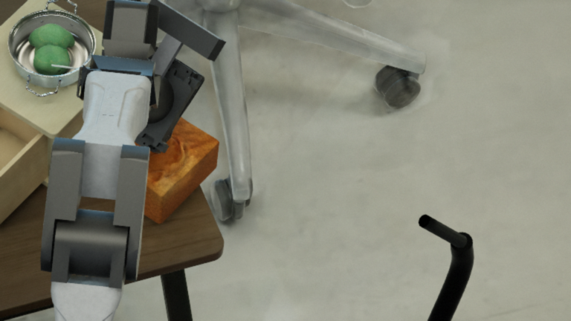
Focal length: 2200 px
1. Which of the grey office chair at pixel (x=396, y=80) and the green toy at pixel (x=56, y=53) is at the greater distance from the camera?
The grey office chair.
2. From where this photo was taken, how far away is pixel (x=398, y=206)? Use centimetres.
342 cm.
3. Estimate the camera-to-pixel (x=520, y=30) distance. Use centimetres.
366 cm.
